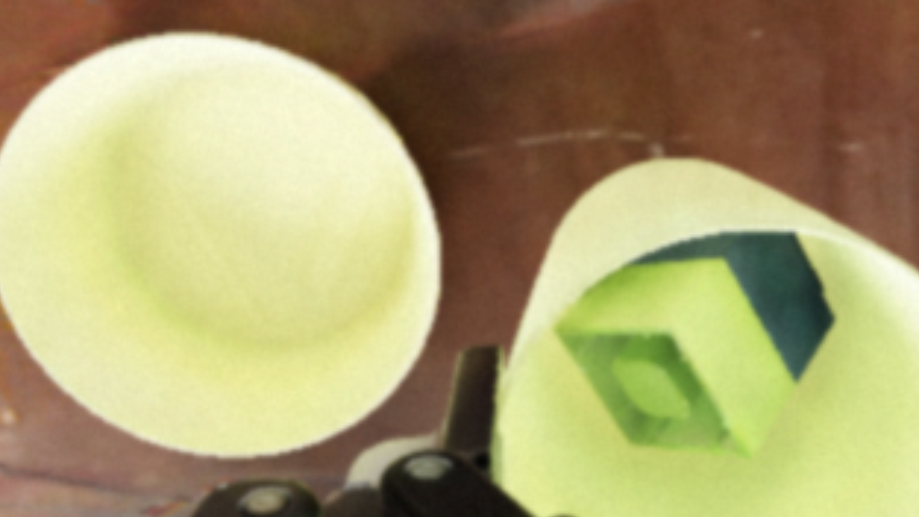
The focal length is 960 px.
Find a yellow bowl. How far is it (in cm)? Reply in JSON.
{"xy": [242, 198], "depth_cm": 29.6}
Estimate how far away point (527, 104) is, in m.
0.292
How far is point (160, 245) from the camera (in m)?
0.301
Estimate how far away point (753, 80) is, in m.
0.290
